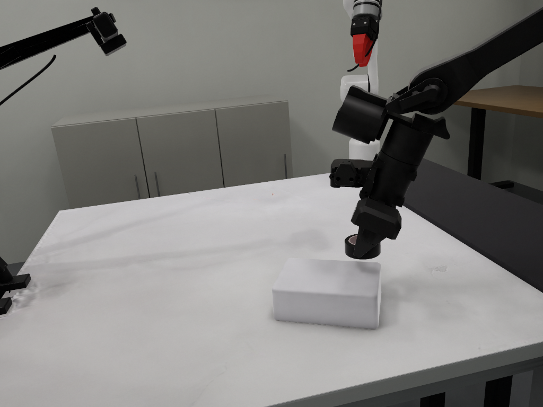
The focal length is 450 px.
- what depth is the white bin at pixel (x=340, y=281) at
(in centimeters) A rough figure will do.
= 67
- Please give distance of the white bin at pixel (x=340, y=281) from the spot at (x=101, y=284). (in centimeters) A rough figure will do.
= 45
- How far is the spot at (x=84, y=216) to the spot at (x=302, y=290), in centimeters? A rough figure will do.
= 79
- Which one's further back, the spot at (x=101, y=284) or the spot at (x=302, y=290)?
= spot at (x=101, y=284)
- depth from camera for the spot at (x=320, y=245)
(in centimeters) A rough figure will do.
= 93
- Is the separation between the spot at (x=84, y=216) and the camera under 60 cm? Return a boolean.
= False
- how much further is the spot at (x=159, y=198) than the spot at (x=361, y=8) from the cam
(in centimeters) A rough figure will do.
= 31
